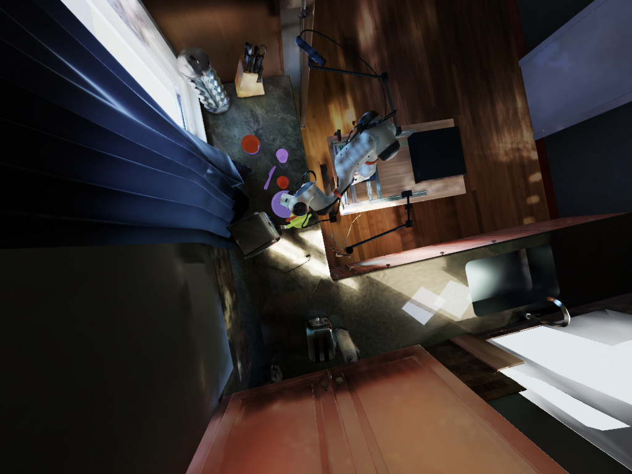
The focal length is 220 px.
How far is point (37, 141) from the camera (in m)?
0.372
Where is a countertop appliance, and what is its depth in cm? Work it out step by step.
Position in the image: (255, 231)
Edge pixels: (246, 216), (265, 249)
Size in the image = sqrt((265 - 246)**2 + (249 - 216)**2) = 38 px
Real size ~ 20.3 cm
Depth = focal length * real size / size in the image = 220 * 20.3 / 38 = 117.5 cm
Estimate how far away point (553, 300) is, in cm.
141.4
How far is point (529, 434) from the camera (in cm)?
89.2
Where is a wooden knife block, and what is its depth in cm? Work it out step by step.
Position in the image: (246, 74)
Edge pixels: (249, 96), (251, 44)
Size in the image = sqrt((251 - 249)**2 + (96 - 44)**2) = 52 px
Real size ~ 31.8 cm
Depth = focal length * real size / size in the image = 220 * 31.8 / 52 = 134.5 cm
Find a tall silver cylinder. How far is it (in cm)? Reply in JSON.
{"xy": [194, 68], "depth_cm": 115.4}
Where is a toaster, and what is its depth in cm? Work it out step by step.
Position in the image: (320, 334)
Edge pixels: (307, 341), (333, 338)
Size in the image = sqrt((333 - 307)**2 + (341 - 338)**2) = 26 px
Real size ~ 15.8 cm
Depth = focal length * real size / size in the image = 220 * 15.8 / 26 = 133.7 cm
